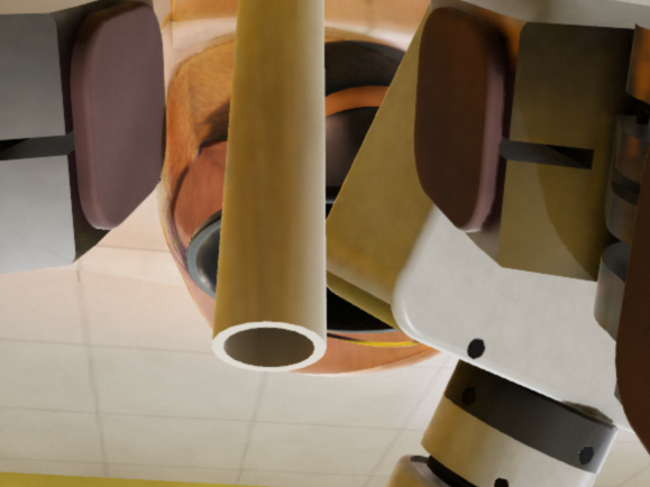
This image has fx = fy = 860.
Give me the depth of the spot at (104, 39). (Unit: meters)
0.111
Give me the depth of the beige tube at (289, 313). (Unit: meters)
0.123
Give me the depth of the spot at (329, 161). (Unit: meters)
0.734
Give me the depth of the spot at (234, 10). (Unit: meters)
0.771
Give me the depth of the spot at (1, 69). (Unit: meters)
0.102
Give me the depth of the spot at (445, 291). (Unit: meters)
0.195
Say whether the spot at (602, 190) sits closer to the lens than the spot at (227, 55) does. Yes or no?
yes
